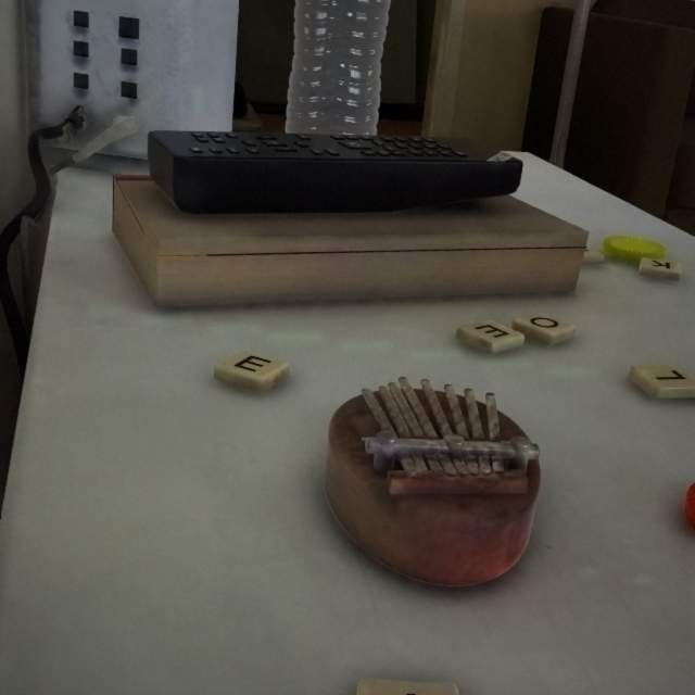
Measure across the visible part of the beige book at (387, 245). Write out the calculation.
Physical size: about 20.3 cm
Edge pixels: (117, 240), (585, 250)
Apparent size = sqrt((585 - 117)^2 + (250 - 240)^2) = 468 px
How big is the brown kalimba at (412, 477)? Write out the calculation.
Physical size: about 5.3 cm
Edge pixels: (324, 460), (536, 503)
Apparent size = sqrt((536 - 324)^2 + (503 - 460)^2) = 216 px
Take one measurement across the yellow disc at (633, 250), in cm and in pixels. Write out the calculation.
Physical size: about 3.2 cm
Edge pixels: (602, 244), (665, 256)
Apparent size = sqrt((665 - 602)^2 + (256 - 244)^2) = 64 px
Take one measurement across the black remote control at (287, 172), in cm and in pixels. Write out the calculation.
Physical size: about 16.4 cm
Edge pixels: (149, 172), (522, 172)
Apparent size = 522 - 149 = 373 px
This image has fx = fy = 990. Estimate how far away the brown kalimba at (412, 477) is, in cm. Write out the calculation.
Depth = focal length * physical size / apparent size = 990 * 5.3 / 216 = 24.3 cm
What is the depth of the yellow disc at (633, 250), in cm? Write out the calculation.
Depth = focal length * physical size / apparent size = 990 * 3.2 / 64 = 49.5 cm
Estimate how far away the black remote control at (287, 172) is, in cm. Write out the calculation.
Depth = focal length * physical size / apparent size = 990 * 16.4 / 373 = 43.5 cm
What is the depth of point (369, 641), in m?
0.21
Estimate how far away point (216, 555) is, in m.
0.23
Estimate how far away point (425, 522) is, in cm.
21.9
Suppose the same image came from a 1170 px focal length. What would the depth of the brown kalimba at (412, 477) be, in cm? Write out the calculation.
Depth = focal length * physical size / apparent size = 1170 * 5.3 / 216 = 28.7 cm
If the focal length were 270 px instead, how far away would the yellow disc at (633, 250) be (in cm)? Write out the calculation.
Depth = focal length * physical size / apparent size = 270 * 3.2 / 64 = 13.5 cm
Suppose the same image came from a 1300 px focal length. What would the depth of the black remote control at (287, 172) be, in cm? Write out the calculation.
Depth = focal length * physical size / apparent size = 1300 * 16.4 / 373 = 57.2 cm
